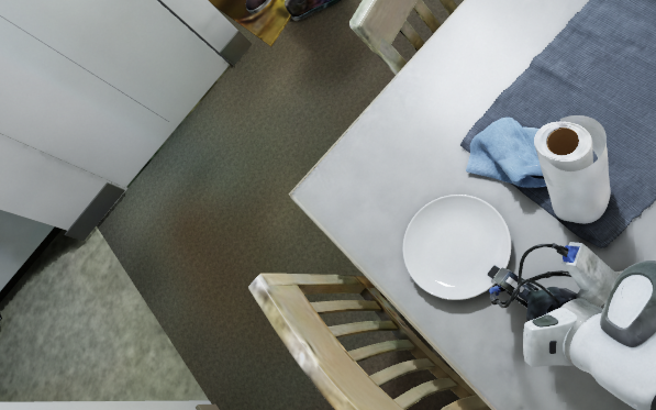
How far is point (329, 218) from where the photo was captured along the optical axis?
46.15 inches

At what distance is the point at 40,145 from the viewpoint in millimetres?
2136

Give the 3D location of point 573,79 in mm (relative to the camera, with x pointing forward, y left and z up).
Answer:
(1027, -455, 233)

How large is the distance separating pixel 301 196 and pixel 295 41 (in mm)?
1354

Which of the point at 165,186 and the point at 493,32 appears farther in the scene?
the point at 165,186

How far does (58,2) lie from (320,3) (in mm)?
1013

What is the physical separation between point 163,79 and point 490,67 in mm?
1590

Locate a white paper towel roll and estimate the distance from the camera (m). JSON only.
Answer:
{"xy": [562, 170], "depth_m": 0.720}

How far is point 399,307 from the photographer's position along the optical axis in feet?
3.44

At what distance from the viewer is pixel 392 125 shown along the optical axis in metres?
1.17

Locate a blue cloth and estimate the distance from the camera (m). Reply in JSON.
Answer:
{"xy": [500, 143], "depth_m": 1.005}

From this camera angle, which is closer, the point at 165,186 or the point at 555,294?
the point at 555,294

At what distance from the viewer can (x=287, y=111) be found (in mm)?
2284

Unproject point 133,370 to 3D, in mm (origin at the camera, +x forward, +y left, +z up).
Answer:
(2229, 785, -669)

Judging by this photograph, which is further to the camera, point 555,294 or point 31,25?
point 31,25

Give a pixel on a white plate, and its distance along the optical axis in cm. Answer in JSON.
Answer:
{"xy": [459, 247], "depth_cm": 102.0}

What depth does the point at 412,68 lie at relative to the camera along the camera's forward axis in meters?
1.19

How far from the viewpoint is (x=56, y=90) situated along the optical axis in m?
2.04

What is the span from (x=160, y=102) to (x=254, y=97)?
15.85 inches

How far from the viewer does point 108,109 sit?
7.313ft

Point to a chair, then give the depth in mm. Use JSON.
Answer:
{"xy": [358, 403], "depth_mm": 898}
